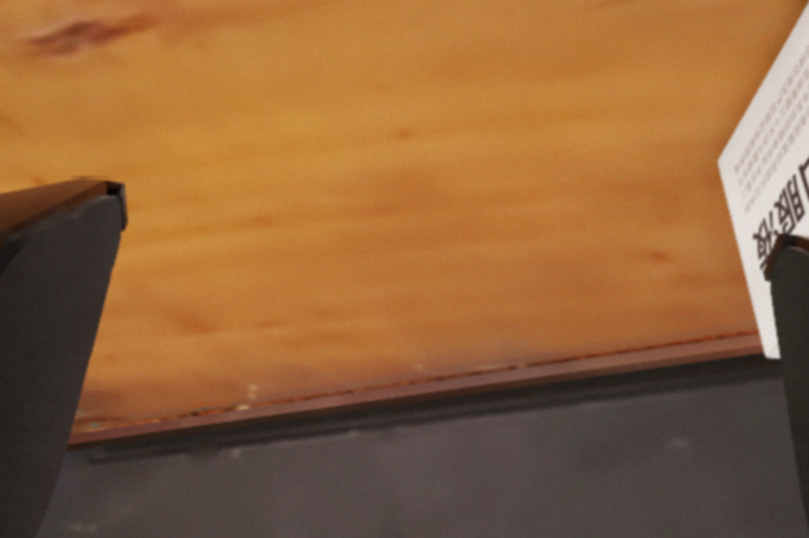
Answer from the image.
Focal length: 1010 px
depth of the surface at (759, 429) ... 43.9 cm.
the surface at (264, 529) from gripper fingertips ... 40.0 cm.
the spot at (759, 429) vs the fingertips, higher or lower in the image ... Lower.
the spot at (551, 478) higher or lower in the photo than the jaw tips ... Lower.
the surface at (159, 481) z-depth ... 51.8 cm.
